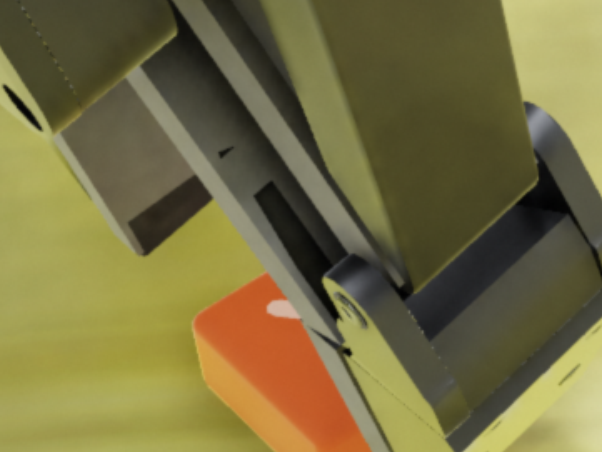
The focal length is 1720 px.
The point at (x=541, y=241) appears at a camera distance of 16.4 cm.
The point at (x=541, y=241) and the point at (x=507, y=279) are 0.5 cm apart.
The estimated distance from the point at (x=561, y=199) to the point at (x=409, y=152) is 2.7 cm.
